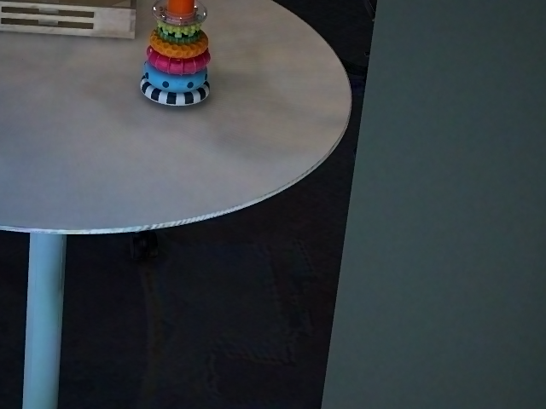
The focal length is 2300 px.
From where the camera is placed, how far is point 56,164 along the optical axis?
332.7cm

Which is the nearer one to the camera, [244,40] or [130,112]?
[130,112]

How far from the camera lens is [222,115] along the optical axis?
137.59 inches

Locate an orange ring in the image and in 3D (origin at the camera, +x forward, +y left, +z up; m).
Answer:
(184, 49), at (3.456, 0.132, 0.232)

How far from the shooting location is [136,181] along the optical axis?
10.850ft

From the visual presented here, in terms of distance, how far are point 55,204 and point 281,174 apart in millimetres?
344

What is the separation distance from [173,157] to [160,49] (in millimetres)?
187

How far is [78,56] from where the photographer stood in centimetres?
361.7

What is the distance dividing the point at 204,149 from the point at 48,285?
1.560 ft

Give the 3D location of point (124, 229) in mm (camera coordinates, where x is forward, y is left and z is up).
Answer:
(3197, 205, -35)

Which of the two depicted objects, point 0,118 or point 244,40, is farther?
point 244,40

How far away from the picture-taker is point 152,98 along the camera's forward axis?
3.50 metres

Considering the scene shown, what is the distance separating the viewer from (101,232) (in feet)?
10.46

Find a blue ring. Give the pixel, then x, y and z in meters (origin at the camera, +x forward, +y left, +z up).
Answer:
(157, 79), at (3.484, 0.175, 0.189)

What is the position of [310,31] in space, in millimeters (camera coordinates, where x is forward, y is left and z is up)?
(3763, -61, 284)

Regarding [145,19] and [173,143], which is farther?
[145,19]

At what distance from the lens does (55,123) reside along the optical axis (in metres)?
3.43

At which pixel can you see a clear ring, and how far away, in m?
(173, 21), 3.432 m

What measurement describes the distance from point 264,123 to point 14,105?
0.38m

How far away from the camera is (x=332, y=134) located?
347.4cm
